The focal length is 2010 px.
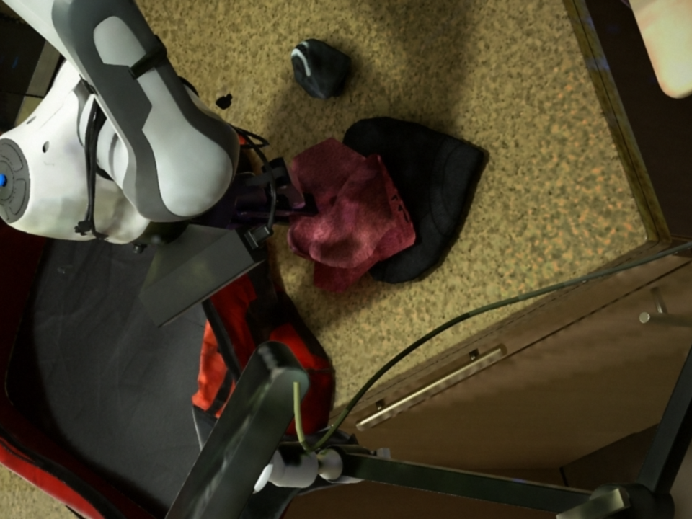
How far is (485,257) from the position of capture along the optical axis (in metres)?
1.860

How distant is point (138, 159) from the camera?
1.546m

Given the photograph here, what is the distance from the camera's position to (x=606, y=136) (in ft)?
5.849

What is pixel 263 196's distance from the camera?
1.809m

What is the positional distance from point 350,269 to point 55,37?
542mm

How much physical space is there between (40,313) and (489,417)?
20.58 inches

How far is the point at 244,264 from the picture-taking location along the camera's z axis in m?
1.693

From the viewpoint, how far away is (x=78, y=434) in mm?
2201

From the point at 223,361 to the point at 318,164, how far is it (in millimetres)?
212

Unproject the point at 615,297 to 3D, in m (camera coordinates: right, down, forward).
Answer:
(0.265, 0.037, 1.982)

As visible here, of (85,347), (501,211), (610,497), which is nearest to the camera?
(610,497)

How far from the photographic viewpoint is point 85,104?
1611mm

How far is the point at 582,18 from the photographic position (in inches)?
72.39

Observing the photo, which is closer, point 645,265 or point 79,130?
point 79,130

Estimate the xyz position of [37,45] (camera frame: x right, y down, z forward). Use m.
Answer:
(-0.339, -0.235, 2.208)

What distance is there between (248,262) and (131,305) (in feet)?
1.630

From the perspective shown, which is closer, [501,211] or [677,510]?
[501,211]
